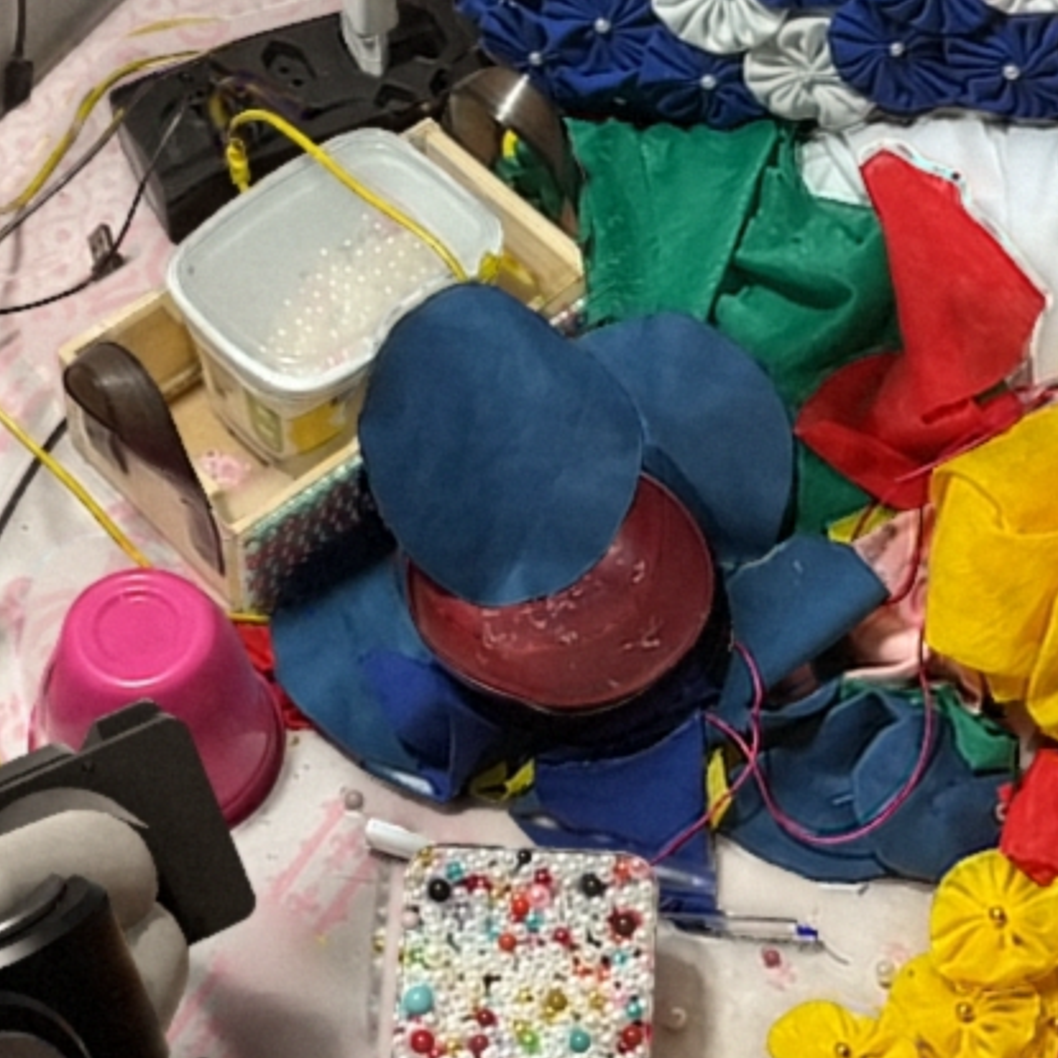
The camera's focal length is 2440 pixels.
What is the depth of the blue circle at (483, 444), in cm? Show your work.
Real span: about 11.3 cm
Edges: (373, 362), (613, 541)
Span in the image = sqrt((613 - 373)^2 + (541 - 362)^2) = 299 px
Distance from the camera = focal length * real span / span in the image = 2440 * 11.3 / 299 = 92.2 cm
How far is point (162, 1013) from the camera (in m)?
0.628
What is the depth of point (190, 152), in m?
1.045
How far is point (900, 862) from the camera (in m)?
0.890
